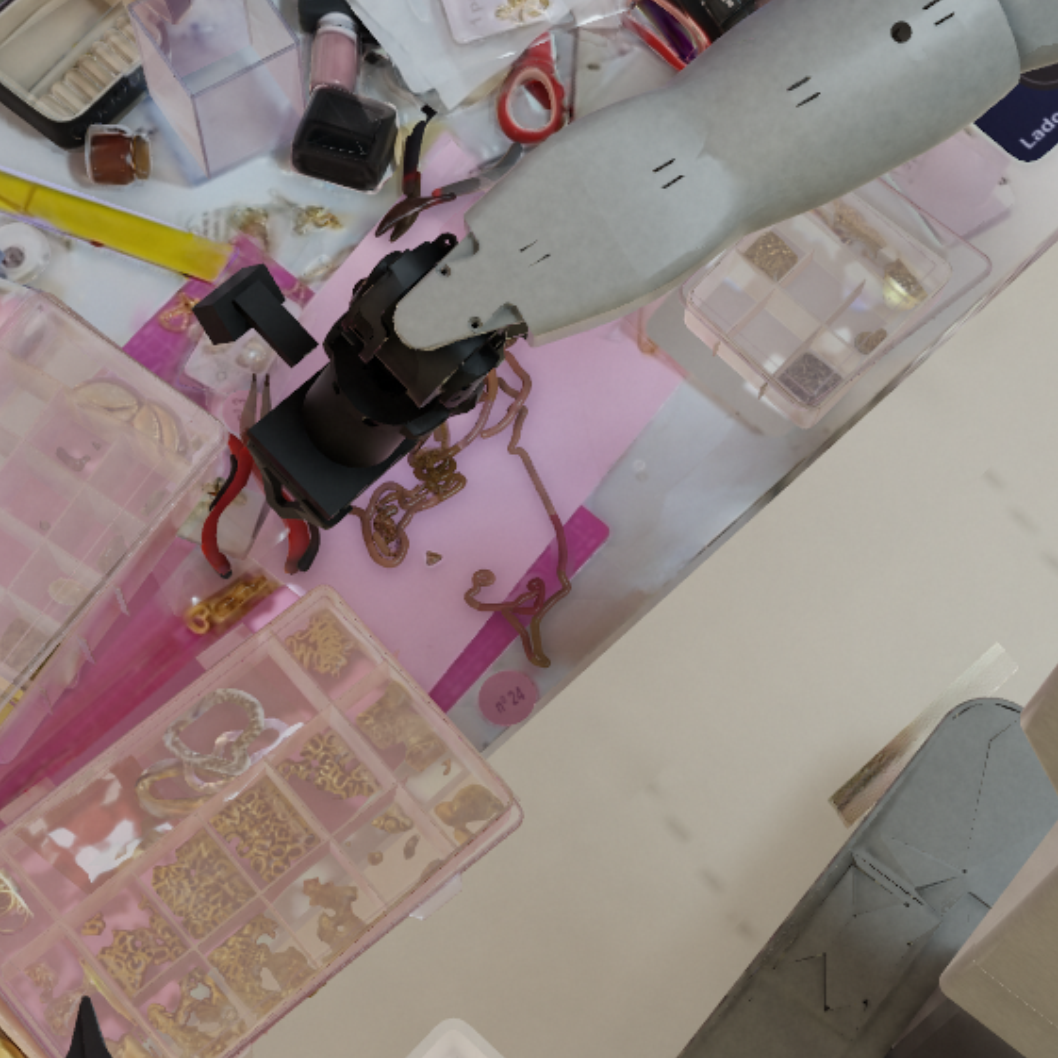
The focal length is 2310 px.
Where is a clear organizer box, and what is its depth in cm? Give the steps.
Pixel: (187, 972)
Edges: (20, 1021), (425, 692)
Size in pixels = √((425 − 20)² + (1021 − 692)²) = 522 px
Physical size ≈ 29.0 cm
Distance from the camera = focal length × physical size ÷ size in pixels = 2310 × 29.0 ÷ 522 = 128.3 cm
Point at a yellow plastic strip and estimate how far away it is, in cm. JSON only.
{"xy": [110, 232], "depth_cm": 146.4}
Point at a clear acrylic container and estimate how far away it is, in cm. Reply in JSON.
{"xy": [231, 53], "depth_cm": 151.4}
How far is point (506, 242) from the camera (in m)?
1.12
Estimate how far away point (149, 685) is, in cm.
136.8
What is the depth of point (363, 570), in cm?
139.4
